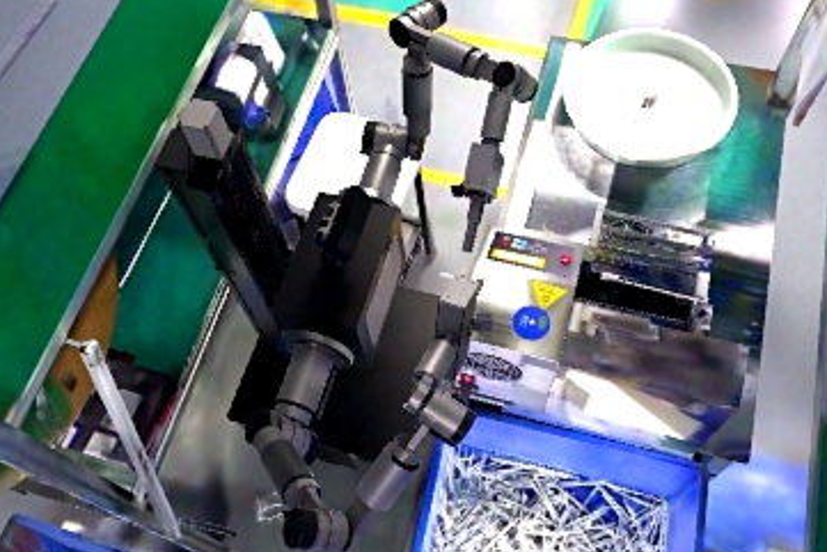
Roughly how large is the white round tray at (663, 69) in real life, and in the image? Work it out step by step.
Real size ~ 40.0 cm
Opposite edges: (563, 98), (737, 98)
Size in pixels = 737 - 563 = 174 px
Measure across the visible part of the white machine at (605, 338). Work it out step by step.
Real size ~ 44.9 cm
Opposite edges: (583, 432), (635, 215)
Size in pixels = sqrt((635 - 583)**2 + (432 - 215)**2) = 223 px
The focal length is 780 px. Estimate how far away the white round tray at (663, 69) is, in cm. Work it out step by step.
Distance from the camera = focal length * real size / size in pixels = 780 * 40.0 / 174 = 179.3 cm
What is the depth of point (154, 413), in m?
1.606
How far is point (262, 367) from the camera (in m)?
2.157
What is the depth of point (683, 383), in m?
1.306
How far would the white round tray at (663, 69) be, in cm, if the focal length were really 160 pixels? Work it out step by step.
Distance from the camera = focal length * real size / size in pixels = 160 * 40.0 / 174 = 36.8 cm
